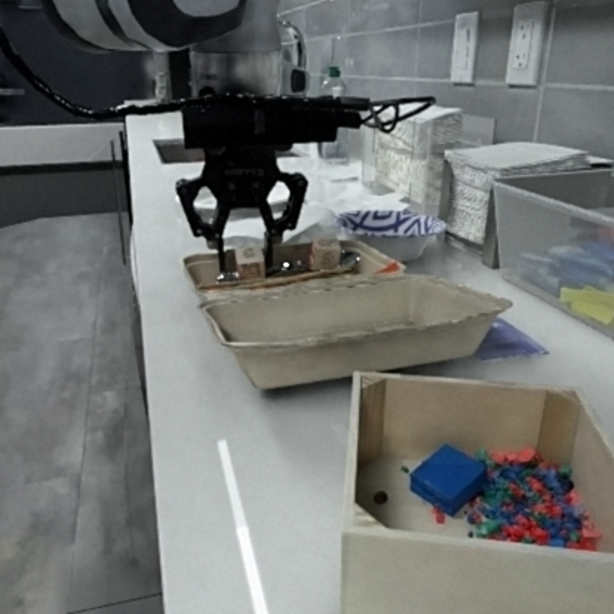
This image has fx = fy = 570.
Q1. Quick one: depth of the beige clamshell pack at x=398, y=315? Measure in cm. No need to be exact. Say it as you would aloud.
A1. fifty-seven centimetres

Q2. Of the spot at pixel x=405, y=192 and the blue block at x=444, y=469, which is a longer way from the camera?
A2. the spot at pixel x=405, y=192

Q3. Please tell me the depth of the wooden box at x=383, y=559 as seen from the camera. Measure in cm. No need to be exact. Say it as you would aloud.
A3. twenty-four centimetres

